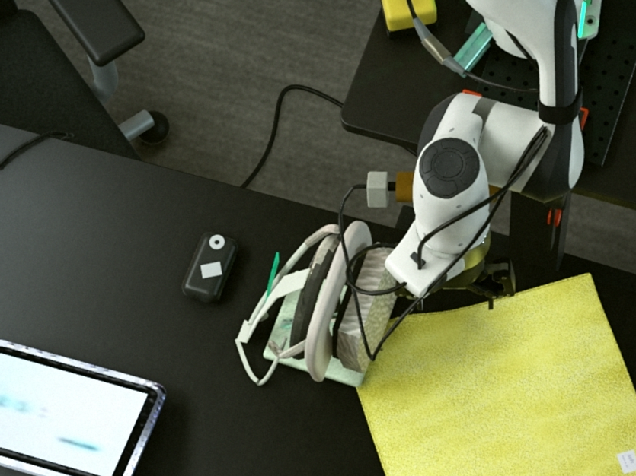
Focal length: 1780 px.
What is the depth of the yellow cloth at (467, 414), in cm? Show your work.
Real size: about 37.4 cm
Edge pixels: (375, 446), (624, 362)
Size in pixels = sqrt((624 - 375)^2 + (446 - 362)^2) = 263 px
Depth = focal length * real size / size in pixels = 1780 * 37.4 / 263 = 253.1 cm
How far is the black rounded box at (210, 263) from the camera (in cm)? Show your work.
Real size: about 9.9 cm
Edge pixels: (197, 299), (222, 236)
Size in pixels = sqrt((222 - 197)^2 + (299 - 236)^2) = 68 px
Depth = focal length * real size / size in pixels = 1780 * 9.9 / 68 = 259.1 cm
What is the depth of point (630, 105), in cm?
254.3
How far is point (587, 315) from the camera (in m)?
2.566
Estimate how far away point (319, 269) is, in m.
2.413
